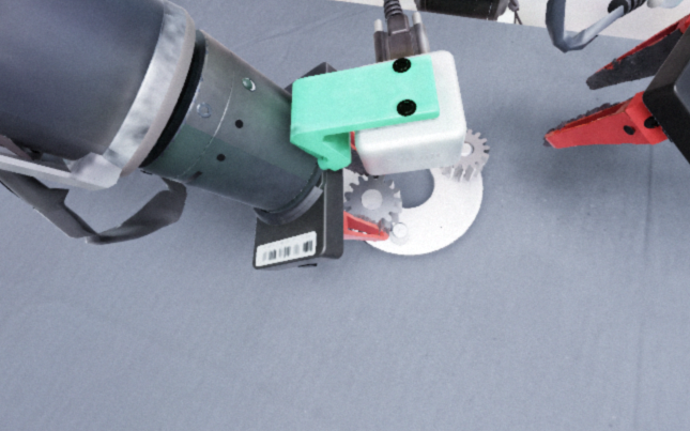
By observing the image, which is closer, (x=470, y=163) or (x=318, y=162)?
(x=318, y=162)

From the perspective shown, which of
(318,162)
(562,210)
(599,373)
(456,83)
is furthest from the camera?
(562,210)

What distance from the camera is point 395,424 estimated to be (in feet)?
0.777

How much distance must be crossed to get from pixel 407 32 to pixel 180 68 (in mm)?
93

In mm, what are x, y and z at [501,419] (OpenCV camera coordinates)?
(116, 150, 225)

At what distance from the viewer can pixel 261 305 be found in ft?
0.934

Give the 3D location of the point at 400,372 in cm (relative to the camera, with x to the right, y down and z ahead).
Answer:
(4.5, 12.5, 24.7)

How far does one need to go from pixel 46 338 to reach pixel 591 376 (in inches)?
18.66

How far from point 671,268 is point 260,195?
1.047ft

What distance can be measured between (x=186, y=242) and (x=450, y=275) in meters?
0.257

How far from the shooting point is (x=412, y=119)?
108 millimetres

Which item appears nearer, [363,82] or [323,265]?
[363,82]

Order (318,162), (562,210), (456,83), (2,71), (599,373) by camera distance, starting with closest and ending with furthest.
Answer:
(2,71), (456,83), (318,162), (599,373), (562,210)

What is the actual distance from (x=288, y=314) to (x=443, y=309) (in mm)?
134

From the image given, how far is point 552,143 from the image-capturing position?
0.690 feet

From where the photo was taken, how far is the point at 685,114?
0.411 ft

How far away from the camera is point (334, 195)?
144mm

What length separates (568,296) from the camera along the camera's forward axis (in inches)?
9.50

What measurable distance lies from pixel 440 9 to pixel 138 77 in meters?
0.699

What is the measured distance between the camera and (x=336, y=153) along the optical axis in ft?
0.428

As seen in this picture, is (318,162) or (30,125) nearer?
(30,125)

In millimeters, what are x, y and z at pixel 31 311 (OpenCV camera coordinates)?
(-307, 94, 324)

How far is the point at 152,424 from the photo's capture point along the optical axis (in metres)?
0.269
